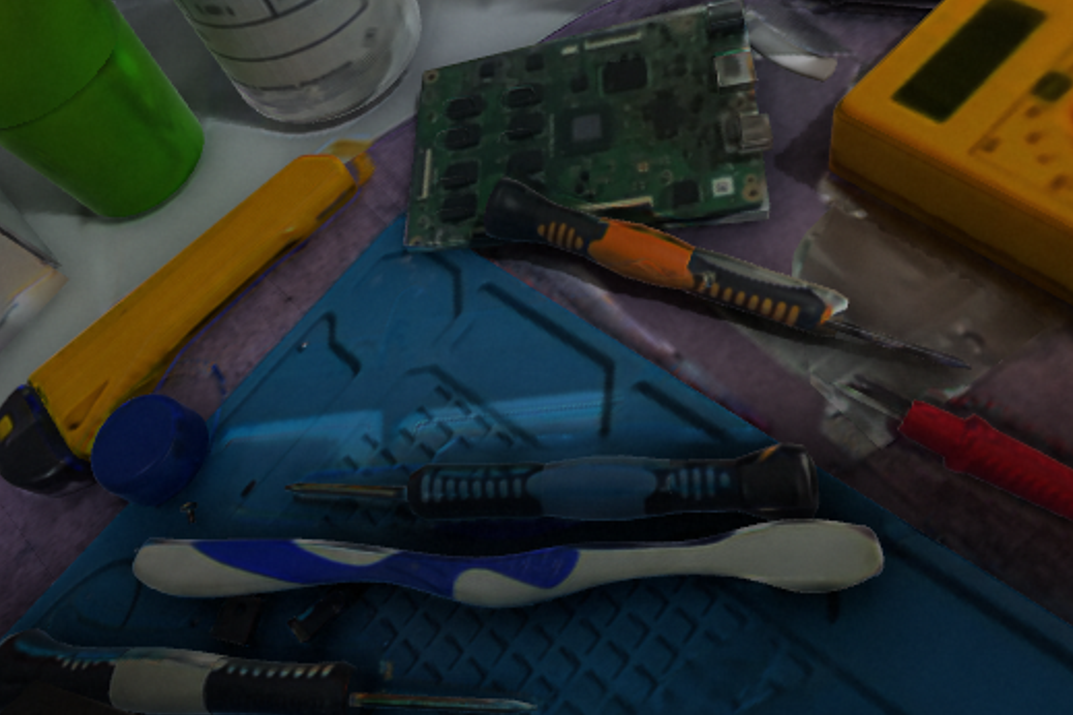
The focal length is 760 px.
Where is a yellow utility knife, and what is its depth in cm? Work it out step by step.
Location: (151, 321)
Edge pixels: (10, 485), (307, 155)
Size in the image = √((307 - 10)² + (485 - 155)²) = 444 px
Actual size ≈ 13.5 cm
Distance from the camera = focal length · actual size / size in the image = 760 · 13.5 / 444 = 23.1 cm
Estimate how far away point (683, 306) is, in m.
0.216
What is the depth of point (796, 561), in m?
0.160
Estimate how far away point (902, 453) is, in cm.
18.4
